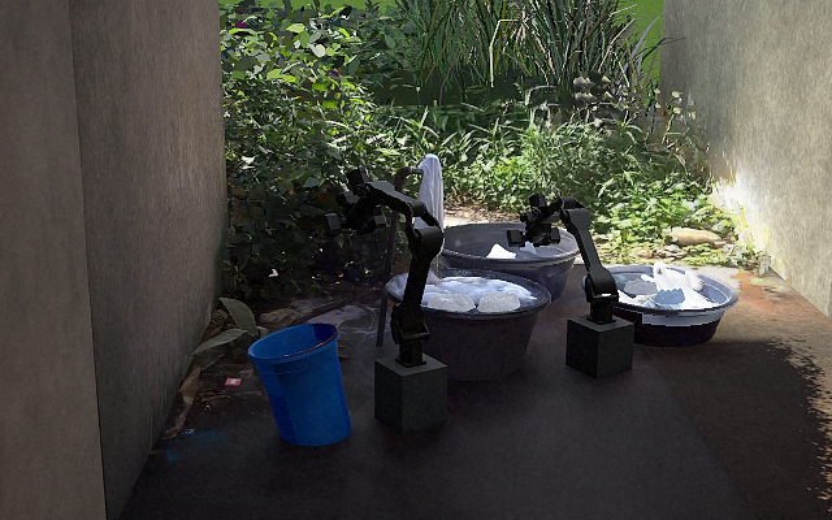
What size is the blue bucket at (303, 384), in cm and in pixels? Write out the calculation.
Real span ~ 32.8 cm
Edges: (291, 327), (306, 445)
Apparent span = sqrt((306 - 291)**2 + (445 - 327)**2) = 119 px
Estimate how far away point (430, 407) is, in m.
2.859
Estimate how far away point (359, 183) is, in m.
2.949
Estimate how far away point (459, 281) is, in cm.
340.5
